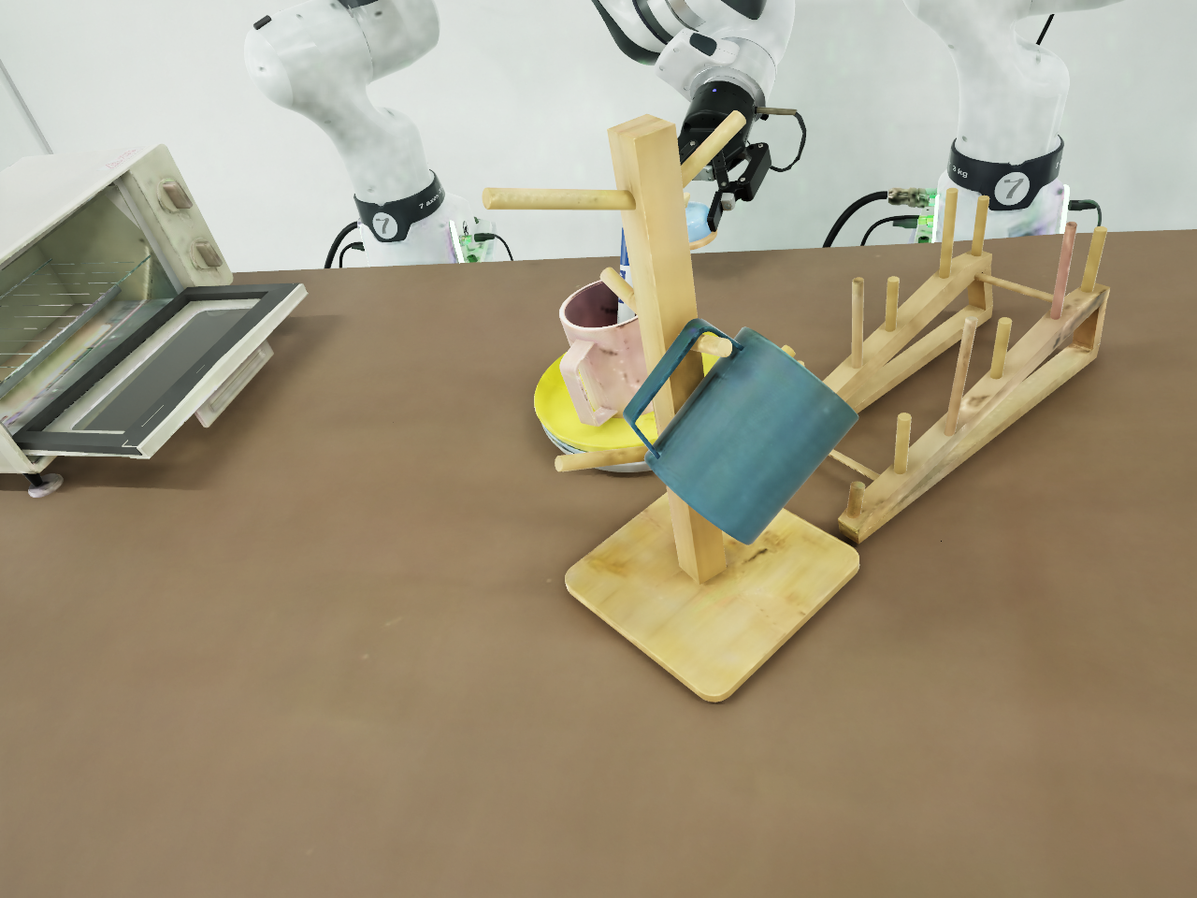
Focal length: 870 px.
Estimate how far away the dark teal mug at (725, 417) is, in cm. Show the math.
True span: about 10.4 cm
Opposite edges: (659, 362), (803, 483)
Span in the image = sqrt((803 - 659)^2 + (483 - 362)^2) = 188 px
Depth = focal length * true span / span in the image = 870 * 10.4 / 188 = 48.1 cm
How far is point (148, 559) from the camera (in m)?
0.759
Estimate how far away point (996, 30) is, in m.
0.888
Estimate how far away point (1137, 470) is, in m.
0.647
